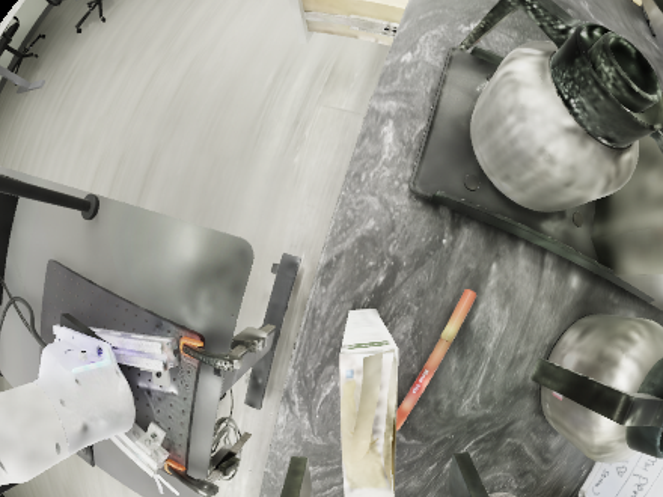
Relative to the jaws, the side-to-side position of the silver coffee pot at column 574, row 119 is 152 mm right.
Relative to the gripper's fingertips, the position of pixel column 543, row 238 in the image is higher.
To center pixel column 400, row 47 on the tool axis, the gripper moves 43 mm right and 345 mm up.
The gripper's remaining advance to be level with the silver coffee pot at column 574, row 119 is 69 mm.
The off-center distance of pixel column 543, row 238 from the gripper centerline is 181 mm right.
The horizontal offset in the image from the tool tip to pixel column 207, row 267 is 241 mm left.
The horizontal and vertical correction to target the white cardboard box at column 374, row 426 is 2 mm left and 13 mm up.
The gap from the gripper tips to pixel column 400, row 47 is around 415 mm.
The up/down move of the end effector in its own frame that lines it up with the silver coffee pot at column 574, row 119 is 196 mm up.
